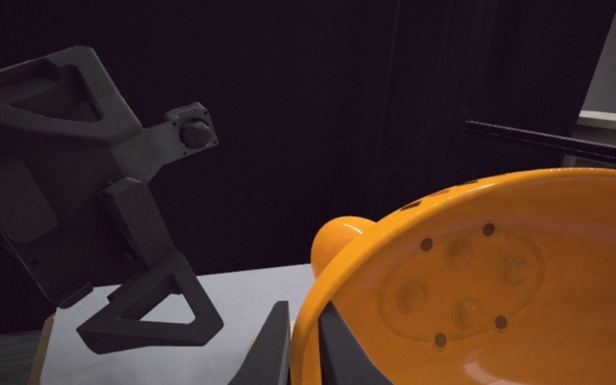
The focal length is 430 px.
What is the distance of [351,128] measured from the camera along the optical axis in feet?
5.06

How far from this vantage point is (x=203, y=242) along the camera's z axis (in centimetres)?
138.6

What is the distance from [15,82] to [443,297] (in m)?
0.19

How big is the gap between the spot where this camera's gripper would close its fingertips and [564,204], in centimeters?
9.4

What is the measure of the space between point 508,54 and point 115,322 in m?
1.44

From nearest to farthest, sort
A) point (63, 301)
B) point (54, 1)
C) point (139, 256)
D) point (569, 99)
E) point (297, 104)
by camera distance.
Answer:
point (63, 301)
point (139, 256)
point (54, 1)
point (569, 99)
point (297, 104)

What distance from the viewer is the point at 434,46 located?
1.59m

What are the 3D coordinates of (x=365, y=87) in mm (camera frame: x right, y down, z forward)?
(203, -373, 1526)

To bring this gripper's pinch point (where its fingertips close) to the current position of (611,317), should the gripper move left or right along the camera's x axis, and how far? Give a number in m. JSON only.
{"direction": "right", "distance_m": 0.102}

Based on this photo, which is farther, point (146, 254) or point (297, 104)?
point (297, 104)

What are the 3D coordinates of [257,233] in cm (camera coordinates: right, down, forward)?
(-17.2, 13.7, 145.7)

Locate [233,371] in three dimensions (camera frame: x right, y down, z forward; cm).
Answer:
(-6.0, 14.4, 34.7)

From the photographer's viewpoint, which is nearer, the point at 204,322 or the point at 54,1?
the point at 204,322

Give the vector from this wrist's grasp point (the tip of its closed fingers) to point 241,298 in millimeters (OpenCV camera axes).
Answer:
(-69, 80, 346)

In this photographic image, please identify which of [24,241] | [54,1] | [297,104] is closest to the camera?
[24,241]

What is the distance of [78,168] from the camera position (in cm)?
23.1

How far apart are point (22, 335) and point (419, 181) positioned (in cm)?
140.2

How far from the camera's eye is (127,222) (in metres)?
0.24

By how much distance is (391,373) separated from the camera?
134 millimetres

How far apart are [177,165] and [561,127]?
111.4 cm

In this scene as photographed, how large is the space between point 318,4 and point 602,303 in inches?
53.55

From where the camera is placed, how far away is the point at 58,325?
1.279 feet

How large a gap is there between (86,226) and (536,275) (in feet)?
0.73

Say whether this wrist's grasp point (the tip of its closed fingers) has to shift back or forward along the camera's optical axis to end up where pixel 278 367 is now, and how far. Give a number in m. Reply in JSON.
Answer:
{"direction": "back", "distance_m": 0.036}

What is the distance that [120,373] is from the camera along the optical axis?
1.102 ft

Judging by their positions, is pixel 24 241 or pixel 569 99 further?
pixel 569 99

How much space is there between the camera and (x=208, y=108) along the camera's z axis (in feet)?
4.18
